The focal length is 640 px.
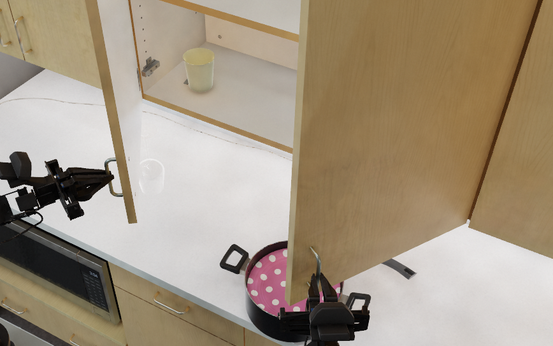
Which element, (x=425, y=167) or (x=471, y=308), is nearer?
(x=425, y=167)

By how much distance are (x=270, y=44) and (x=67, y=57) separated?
546mm

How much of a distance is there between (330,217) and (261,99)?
64.0cm

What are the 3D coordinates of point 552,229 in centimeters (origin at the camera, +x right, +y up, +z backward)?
(55.4, -11.2, -128.4)

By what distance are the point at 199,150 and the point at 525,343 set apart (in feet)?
3.611

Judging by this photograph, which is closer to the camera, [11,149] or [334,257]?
[334,257]

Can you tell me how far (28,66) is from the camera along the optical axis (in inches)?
90.73

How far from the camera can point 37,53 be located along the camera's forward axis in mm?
1770

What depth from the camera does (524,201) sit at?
1278mm

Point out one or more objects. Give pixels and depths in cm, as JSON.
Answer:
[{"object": "blue-grey flat pan", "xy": [402, 269], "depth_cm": 162.4}, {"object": "pot", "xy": [257, 317], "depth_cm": 152.5}, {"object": "cabinet door", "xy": [121, 92], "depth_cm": 125.3}, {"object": "pale green beaker", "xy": [200, 62], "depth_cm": 170.7}, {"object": "drawer", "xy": [10, 302], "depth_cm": 241.0}]

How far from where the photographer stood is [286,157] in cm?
203.8

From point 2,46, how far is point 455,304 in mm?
1433

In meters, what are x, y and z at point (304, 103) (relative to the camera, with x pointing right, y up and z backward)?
(0.040, 0.098, -0.904)

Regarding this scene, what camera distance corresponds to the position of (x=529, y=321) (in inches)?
63.19

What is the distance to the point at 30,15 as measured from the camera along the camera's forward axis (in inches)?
66.31

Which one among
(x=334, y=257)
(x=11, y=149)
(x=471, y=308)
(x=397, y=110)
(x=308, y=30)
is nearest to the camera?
(x=308, y=30)

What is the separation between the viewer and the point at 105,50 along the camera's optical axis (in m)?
1.083

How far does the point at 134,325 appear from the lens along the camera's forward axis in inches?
78.54
